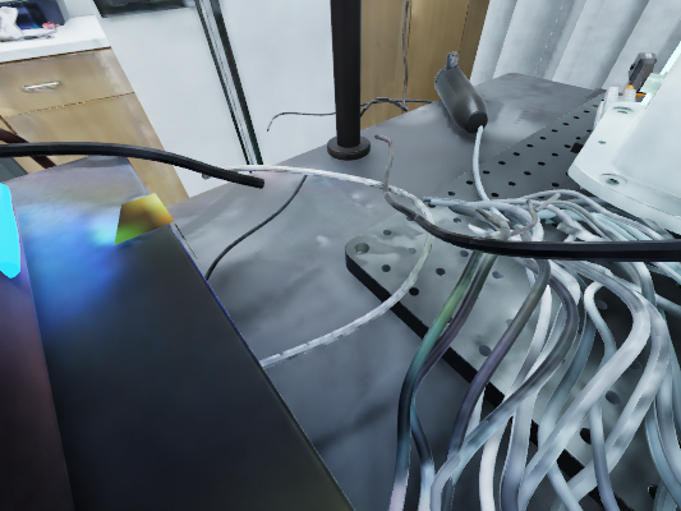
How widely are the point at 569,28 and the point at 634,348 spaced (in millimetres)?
847

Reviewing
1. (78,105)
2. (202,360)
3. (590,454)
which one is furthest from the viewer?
(78,105)

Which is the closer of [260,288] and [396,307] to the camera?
[396,307]

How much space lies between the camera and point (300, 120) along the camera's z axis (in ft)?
4.542

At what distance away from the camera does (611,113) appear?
266mm

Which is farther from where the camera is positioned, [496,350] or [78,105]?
[78,105]

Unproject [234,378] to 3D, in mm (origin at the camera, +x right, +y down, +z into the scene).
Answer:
(-27, 32, 77)

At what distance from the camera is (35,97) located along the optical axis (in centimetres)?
108.1

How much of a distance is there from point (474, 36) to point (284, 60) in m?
1.126

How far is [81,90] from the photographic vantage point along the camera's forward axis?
111.6cm

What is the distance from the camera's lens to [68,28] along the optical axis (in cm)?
119.8

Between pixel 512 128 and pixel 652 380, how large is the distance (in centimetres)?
33.8

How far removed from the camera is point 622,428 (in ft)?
0.359

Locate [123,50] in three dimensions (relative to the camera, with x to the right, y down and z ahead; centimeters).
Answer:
(-71.2, -67.3, 99.0)

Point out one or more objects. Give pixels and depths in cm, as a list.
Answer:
- kitchen drawer (96, 70): 109.8 cm
- black cylinder (452, 82): 38.2 cm

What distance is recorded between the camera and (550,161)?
0.913 ft

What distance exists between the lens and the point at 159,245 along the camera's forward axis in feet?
0.374

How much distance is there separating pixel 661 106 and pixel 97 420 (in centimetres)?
30.6
